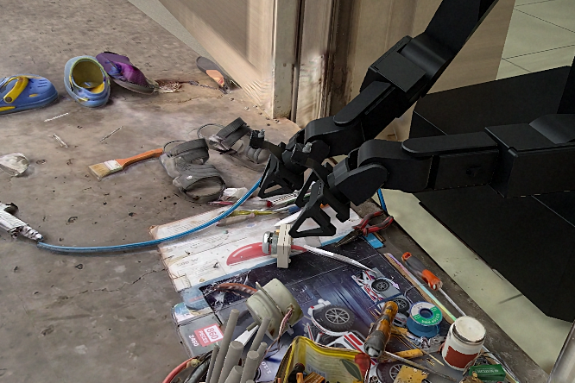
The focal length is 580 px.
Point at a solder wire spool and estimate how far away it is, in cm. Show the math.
Pixel: (419, 320)
Opposite edges: (420, 337), (428, 301)
Apparent size = √((428 − 420)² + (337 − 301)²) = 37 px
Real size ≈ 6.0 cm
Distance = focal length × real size / apparent size = 580 × 6.0 / 37 = 94.1 cm
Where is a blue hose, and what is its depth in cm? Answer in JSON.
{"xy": [255, 186], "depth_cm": 122.6}
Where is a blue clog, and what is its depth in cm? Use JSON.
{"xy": [31, 90], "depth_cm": 158.7}
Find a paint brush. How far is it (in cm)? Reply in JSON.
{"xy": [106, 168], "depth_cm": 133.3}
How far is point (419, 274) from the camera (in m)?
1.04
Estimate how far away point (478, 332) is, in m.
0.84
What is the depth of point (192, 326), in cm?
95.1
